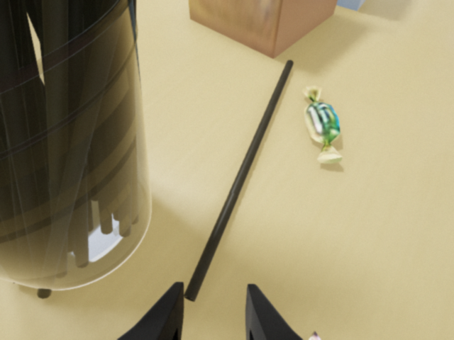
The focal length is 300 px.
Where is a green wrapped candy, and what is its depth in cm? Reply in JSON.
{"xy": [324, 127], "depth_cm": 19.5}
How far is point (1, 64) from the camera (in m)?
0.08
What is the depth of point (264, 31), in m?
0.25
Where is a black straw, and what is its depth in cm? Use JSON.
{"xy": [223, 222], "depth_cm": 15.9}
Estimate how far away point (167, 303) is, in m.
0.09
